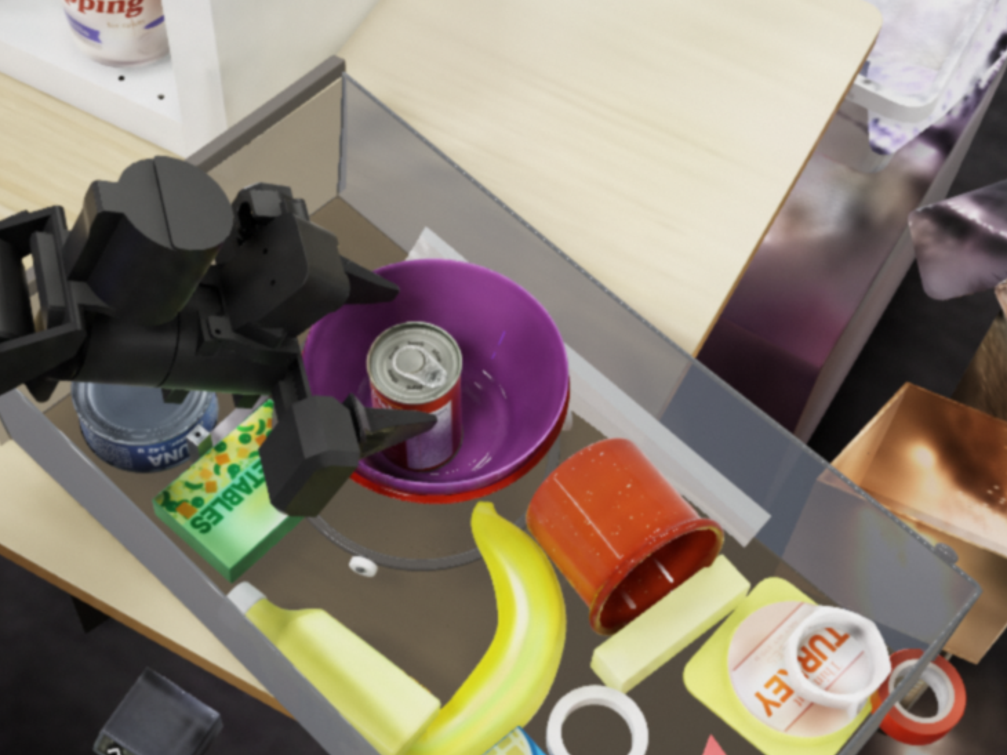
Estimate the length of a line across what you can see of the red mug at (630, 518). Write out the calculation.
Actual size ≈ 8.0 cm
Edge pixels: (558, 569), (674, 487)
Size in pixels = √((674 − 558)² + (569 − 487)²) = 142 px
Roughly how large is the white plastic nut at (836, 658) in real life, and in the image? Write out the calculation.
Actual size ≈ 5.8 cm
Edge pixels: (805, 698), (868, 619)
Size in pixels = √((868 − 805)² + (698 − 619)²) = 101 px
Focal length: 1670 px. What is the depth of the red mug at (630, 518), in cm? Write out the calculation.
Distance from the camera = focal length × actual size / size in pixels = 1670 × 8.0 / 142 = 94.1 cm
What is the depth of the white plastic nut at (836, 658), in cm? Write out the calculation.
Distance from the camera = focal length × actual size / size in pixels = 1670 × 5.8 / 101 = 95.9 cm
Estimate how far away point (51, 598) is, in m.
1.892
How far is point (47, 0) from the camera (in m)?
1.162
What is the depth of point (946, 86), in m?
1.633
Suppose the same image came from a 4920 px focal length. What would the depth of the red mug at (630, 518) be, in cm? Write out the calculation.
Distance from the camera = focal length × actual size / size in pixels = 4920 × 8.0 / 142 = 277.2 cm
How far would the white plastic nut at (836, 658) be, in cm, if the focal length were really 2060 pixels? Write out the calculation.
Distance from the camera = focal length × actual size / size in pixels = 2060 × 5.8 / 101 = 118.3 cm
